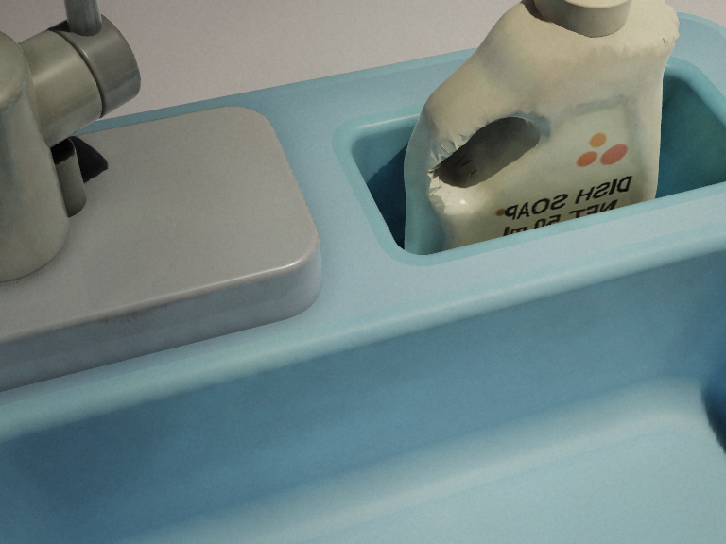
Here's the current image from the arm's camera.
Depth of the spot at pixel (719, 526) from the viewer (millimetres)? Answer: That's 239 mm.
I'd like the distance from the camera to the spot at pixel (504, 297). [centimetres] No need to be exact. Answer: 21 cm from the camera.
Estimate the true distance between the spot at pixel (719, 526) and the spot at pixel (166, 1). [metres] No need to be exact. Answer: 0.31 m or so.
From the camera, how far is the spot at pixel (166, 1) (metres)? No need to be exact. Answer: Its depth is about 0.42 m.
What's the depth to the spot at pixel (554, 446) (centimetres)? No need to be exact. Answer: That's 25 cm.
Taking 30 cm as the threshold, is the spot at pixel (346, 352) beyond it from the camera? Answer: No.
